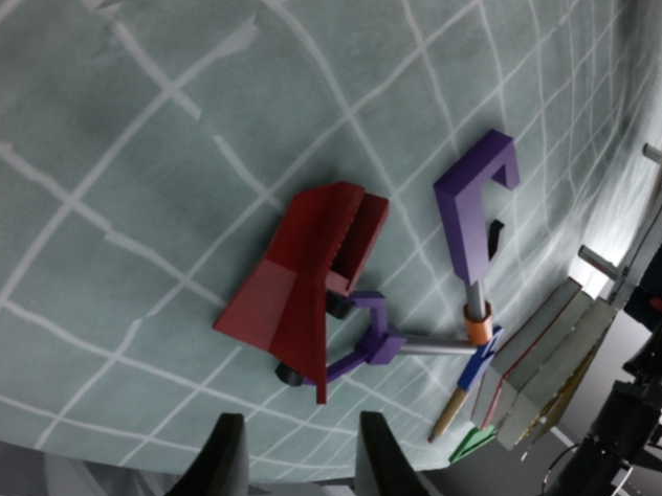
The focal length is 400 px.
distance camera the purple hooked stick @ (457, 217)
About 0.184m.
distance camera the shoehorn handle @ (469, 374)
About 0.389m.
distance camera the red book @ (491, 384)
About 0.464m.
